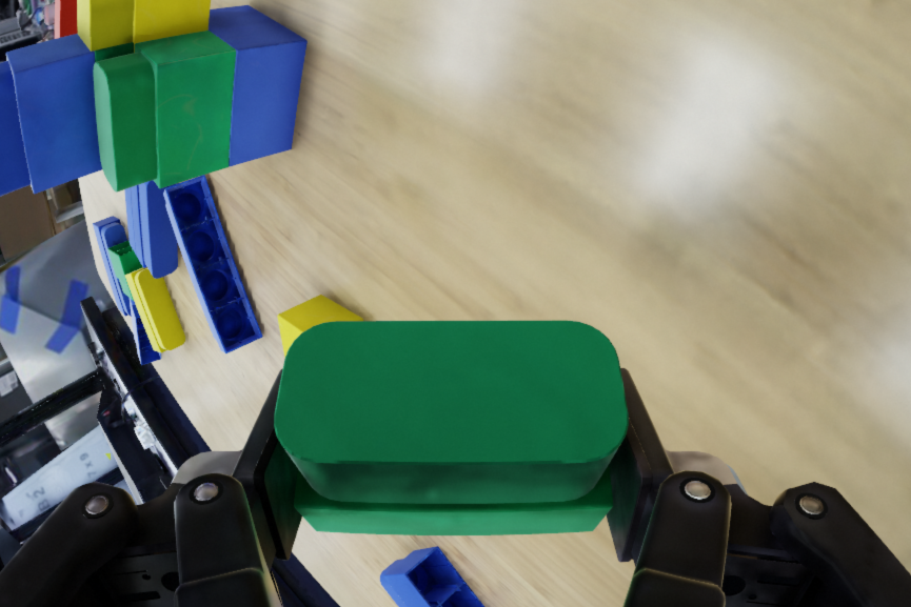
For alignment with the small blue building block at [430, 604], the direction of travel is left.
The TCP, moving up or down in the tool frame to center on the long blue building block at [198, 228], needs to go 1.0 inches down.
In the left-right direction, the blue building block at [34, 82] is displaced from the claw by 7.0 inches to the left.
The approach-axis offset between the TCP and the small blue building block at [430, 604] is 4.3 inches.
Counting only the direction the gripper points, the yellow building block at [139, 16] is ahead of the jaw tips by 4.6 inches.
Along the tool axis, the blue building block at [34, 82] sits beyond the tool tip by 3.4 inches.
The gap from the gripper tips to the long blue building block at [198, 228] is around 12.8 inches.
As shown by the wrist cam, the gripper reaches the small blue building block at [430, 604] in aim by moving down.
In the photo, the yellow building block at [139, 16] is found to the left of the gripper.
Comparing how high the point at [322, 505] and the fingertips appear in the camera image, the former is lower.
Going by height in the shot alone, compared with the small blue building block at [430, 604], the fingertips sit higher.
